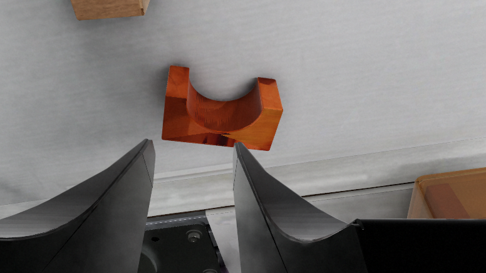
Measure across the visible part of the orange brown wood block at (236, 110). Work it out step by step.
Real size ≈ 5.9 cm
Edges: (164, 102), (281, 115)
Size in the image = sqrt((281 - 164)^2 + (115 - 102)^2) = 118 px
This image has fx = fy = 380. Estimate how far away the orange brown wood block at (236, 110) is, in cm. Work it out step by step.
Depth = focal length * real size / size in the image = 380 * 5.9 / 118 = 19.0 cm
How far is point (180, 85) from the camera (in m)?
0.191
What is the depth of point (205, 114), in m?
0.207
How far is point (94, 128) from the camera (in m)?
0.235
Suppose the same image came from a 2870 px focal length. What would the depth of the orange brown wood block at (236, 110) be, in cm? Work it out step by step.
Depth = focal length * real size / size in the image = 2870 * 5.9 / 118 = 143.5 cm
